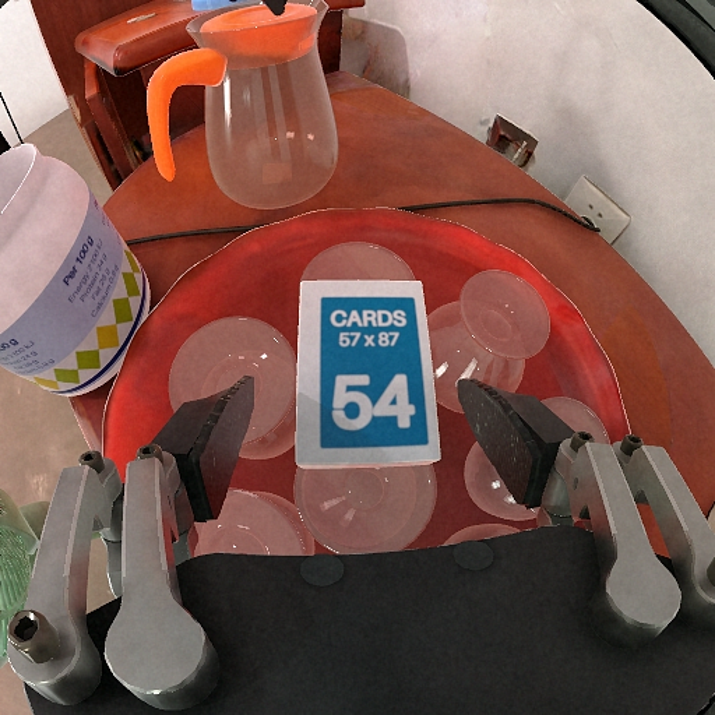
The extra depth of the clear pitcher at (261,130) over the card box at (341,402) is 9.4 centimeters.
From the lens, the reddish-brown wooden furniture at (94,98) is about 25.1 centimeters away.
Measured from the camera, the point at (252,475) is 22.1 centimeters away.
